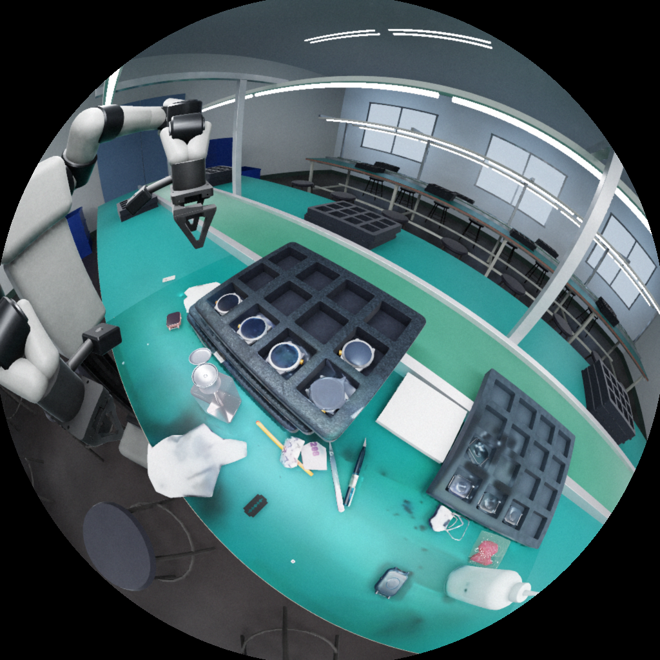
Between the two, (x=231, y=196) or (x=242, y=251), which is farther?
(x=231, y=196)

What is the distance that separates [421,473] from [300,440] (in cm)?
23.4

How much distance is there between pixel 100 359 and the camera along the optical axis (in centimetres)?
46.8

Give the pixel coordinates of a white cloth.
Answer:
[200,456]

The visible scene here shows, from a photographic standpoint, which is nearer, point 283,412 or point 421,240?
point 283,412

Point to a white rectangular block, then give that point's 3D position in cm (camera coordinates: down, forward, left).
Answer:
[429, 430], at (19.4, 38.8, -19.1)

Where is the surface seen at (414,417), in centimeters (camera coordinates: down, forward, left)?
(16.8, 40.4, -16.2)

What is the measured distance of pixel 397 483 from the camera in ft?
1.092

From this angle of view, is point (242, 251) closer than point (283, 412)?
No

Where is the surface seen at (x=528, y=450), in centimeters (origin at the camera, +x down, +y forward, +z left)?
(25.6, 31.4, -42.0)

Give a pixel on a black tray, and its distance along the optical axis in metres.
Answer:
(298,299), 0.438 metres

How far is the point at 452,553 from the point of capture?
0.232m

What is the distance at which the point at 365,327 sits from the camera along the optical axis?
37.5 centimetres

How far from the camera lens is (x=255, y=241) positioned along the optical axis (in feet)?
2.512

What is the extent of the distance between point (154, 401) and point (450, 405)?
0.603 m

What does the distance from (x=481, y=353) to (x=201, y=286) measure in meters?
0.817

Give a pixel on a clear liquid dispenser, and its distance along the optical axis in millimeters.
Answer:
(228, 401), 337 millimeters

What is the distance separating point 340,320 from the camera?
0.401m

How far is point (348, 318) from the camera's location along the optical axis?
383 millimetres

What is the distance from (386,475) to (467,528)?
0.705 ft

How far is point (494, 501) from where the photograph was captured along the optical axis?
273mm
